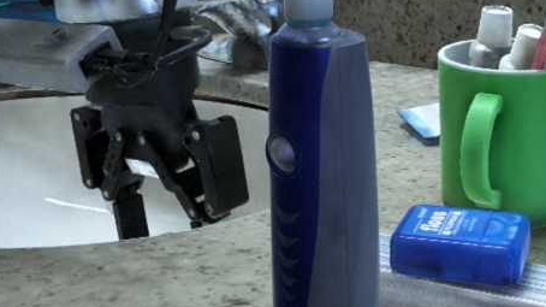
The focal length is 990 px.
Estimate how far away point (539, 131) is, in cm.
48.9
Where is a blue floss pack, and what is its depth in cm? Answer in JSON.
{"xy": [439, 257], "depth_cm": 38.3}
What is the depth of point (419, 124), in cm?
66.3
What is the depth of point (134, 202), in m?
0.69
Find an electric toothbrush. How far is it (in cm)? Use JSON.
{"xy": [312, 243], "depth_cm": 25.7}
